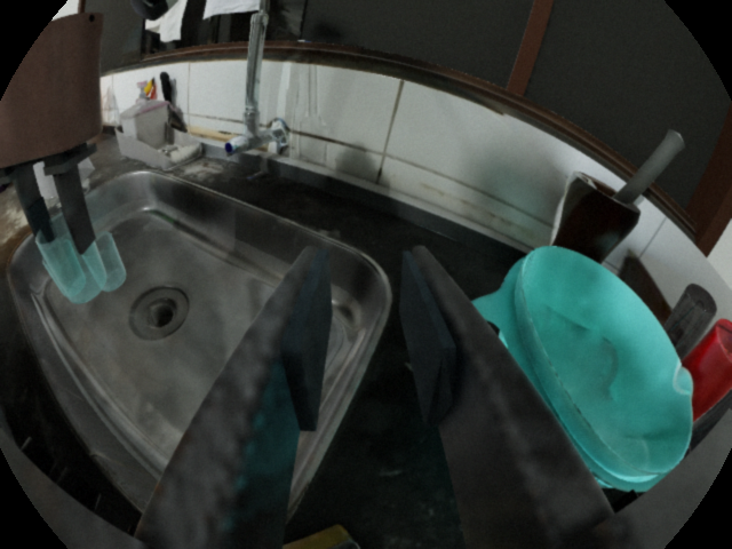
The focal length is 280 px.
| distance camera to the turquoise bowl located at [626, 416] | 16cm |
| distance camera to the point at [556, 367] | 24cm |
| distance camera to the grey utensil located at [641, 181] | 19cm |
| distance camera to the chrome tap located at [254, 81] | 29cm |
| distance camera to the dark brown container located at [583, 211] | 23cm |
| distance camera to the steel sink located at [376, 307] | 30cm |
